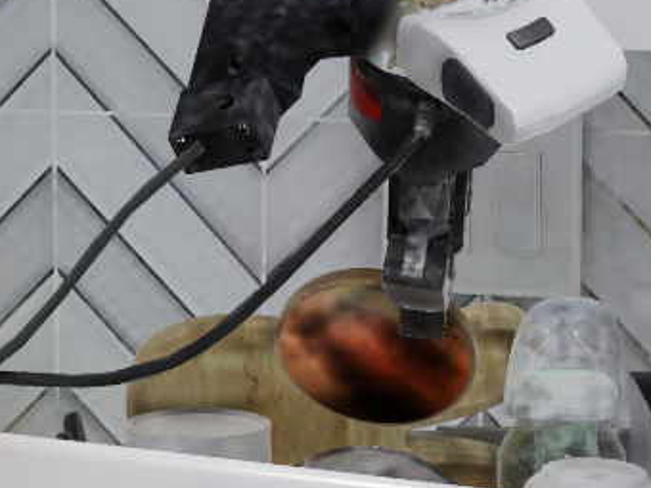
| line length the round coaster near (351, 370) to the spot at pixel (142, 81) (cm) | 56 |
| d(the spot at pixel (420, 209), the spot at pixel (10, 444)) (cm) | 54 |
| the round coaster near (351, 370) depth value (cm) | 129 |
